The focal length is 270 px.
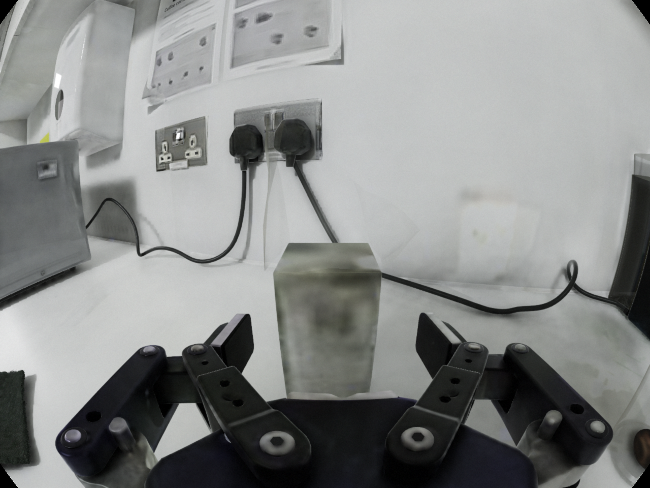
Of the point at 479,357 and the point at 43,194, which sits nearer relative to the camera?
the point at 479,357

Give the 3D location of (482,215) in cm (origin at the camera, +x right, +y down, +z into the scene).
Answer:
(20.4, -3.7, 30.9)

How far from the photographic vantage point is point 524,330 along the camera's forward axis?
0.742 ft

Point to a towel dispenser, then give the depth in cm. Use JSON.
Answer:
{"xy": [78, 97], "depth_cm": 33.1}

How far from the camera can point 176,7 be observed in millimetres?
343

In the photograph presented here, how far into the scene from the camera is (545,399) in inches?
1.94

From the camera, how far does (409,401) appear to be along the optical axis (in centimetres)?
6.1

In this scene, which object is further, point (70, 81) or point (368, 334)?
point (70, 81)

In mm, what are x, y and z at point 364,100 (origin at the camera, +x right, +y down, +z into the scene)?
(52, -186, 315)

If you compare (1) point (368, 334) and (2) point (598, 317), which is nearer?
(1) point (368, 334)

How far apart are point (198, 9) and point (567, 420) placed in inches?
25.40

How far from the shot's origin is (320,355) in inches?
4.17

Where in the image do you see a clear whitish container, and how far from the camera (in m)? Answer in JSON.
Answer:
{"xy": [336, 253], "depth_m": 0.095}

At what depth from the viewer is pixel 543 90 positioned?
0.23m

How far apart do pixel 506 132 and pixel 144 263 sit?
0.61 m

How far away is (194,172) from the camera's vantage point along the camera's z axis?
1.401ft

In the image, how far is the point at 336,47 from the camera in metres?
0.29

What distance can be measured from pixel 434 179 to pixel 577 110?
0.25m

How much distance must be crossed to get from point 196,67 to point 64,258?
1.382 ft
